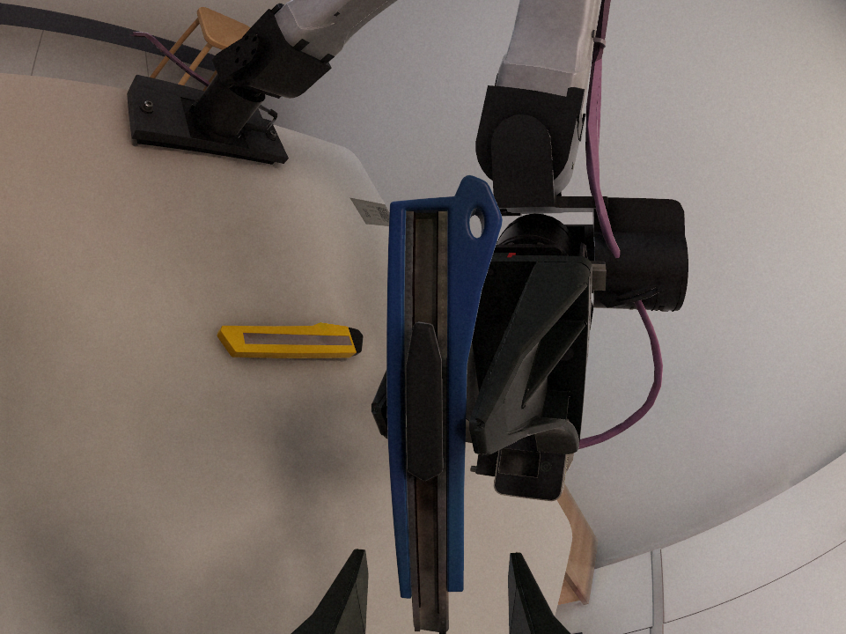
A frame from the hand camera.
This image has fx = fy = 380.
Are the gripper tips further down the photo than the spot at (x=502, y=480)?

yes

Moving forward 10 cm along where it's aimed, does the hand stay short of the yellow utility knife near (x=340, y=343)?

yes

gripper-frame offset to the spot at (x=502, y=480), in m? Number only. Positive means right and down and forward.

[0.034, 0.028, 0.115]

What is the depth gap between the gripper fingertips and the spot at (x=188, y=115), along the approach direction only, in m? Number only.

0.230

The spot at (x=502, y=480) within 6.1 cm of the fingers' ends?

no

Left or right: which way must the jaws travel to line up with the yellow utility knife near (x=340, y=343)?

left

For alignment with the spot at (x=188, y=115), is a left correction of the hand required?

yes

